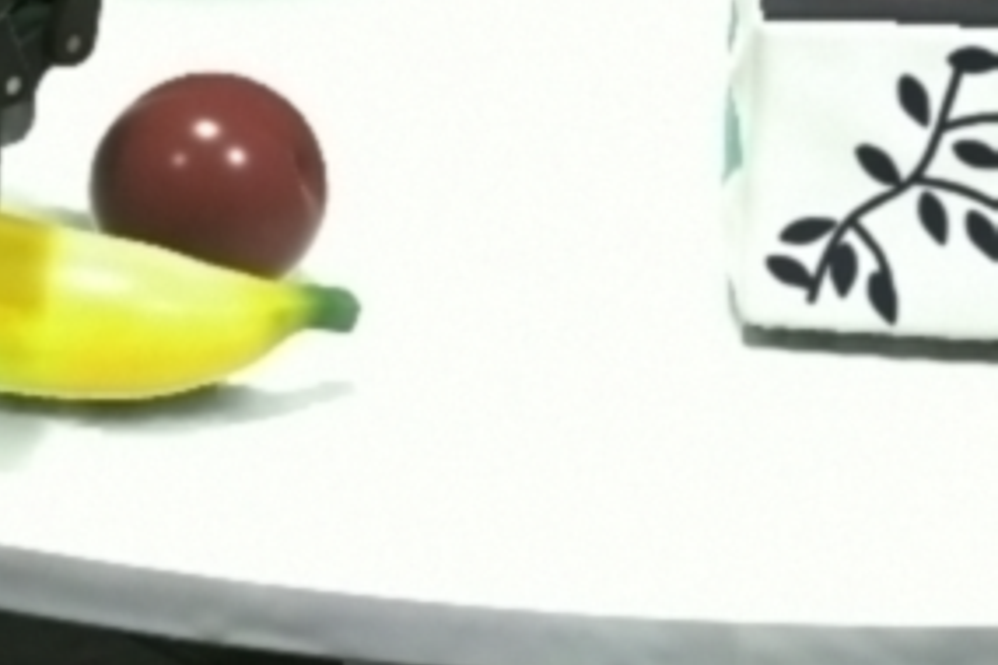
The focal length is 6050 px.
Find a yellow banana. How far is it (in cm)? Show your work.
Location: (15, 327)
Edge pixels: (24, 394), (69, 228)
Apparent span = sqrt((69 - 24)^2 + (394 - 228)^2) = 172 px
Physical span ≈ 3.7 cm
Distance from the camera = focal length * physical span / apparent span = 6050 * 3.7 / 172 = 130.1 cm
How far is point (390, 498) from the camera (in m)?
1.285
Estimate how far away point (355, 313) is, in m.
1.326
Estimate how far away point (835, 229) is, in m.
1.355
